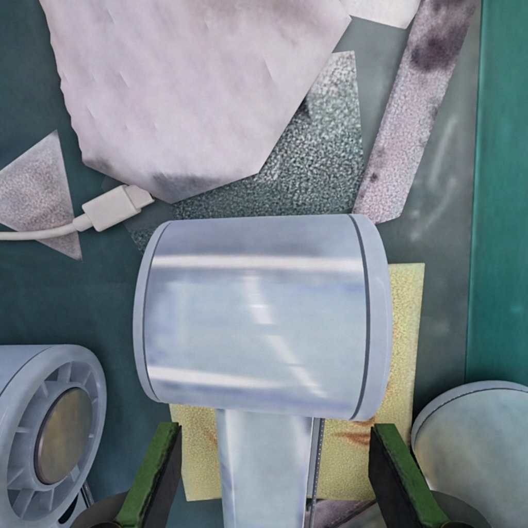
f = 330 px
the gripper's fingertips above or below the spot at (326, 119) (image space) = Below
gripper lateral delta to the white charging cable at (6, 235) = 98 mm to the left
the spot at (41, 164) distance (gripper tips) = 131 mm
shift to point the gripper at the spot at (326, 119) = 17 mm to the right; 116 mm up
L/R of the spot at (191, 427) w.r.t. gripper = Left
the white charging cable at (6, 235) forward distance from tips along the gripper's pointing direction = 8 mm
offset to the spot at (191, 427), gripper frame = 37 mm to the left; 12 mm down; 20 mm forward
